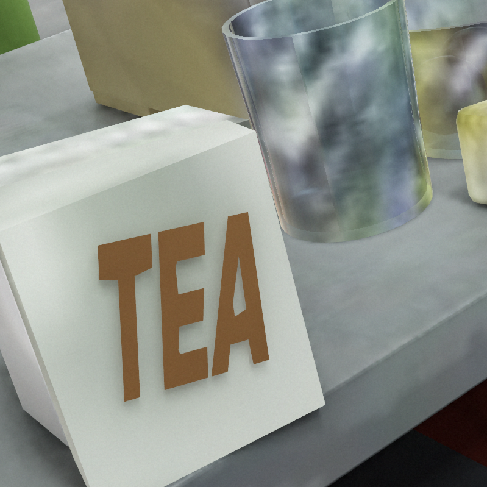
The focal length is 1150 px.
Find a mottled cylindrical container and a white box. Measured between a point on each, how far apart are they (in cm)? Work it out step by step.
Mottled cylindrical container: pixel (348, 167), depth ≈ 48.4 cm
White box: pixel (169, 356), depth ≈ 34.9 cm
Gap across the image ≈ 8.5 cm
Depth gap = 48.4 - 34.9 = 13.5 cm
Total distance = sqrt(gap across the image^2 + depth gap^2) = sqrt(8.5^2 + 13.5^2) = 16.0 cm
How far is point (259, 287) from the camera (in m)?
0.362
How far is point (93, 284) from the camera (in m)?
0.334
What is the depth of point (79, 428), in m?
0.344
